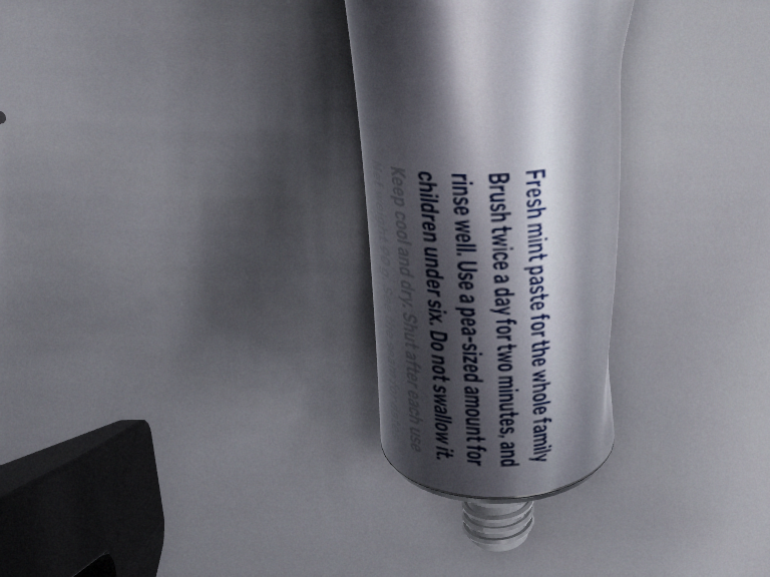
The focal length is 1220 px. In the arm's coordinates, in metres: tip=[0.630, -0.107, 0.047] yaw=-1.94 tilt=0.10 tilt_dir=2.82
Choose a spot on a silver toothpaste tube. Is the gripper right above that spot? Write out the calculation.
Silver toothpaste tube: at (458, 108)
Where the gripper would land: (483, 307)
Gap right in the picture ≈ -0.003 m
Gap up in the picture ≈ 0.025 m
Picture right, in the arm's axes = (cos(yaw), sin(yaw)) = (cos(-1.94), sin(-1.94)) = (-0.361, -0.933)
Picture up, in the arm's axes = (-sin(yaw), cos(yaw)) = (0.933, -0.361)
Move = gap right * picture right + gap up * picture up = -0.003 * (-0.361, -0.933) + 0.025 * (0.933, -0.361) = (0.024, -0.006) m
Target = tip + move = (0.630, -0.107) + (0.024, -0.006) = (0.654, -0.113) m
Distance to move = sqrt(0.024^2 + (-0.006)^2) = 0.025 m
Lined up (within 0.02 m)? 0.025 >= 0.02, so no
